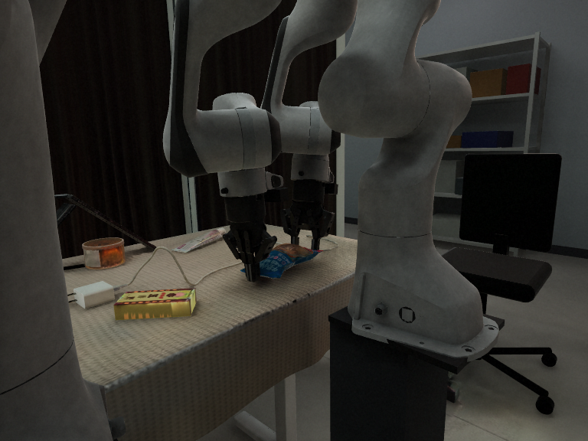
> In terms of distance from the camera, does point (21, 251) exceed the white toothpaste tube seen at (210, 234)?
no
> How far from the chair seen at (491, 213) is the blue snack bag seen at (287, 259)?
1409 millimeters
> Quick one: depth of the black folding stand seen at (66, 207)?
853 millimeters
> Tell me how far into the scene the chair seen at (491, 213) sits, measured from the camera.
1805 millimeters
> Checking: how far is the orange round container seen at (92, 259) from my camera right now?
858 millimeters
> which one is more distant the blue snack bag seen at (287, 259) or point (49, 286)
the blue snack bag seen at (287, 259)
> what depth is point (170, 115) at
531 millimeters
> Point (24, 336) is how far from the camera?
213 millimeters
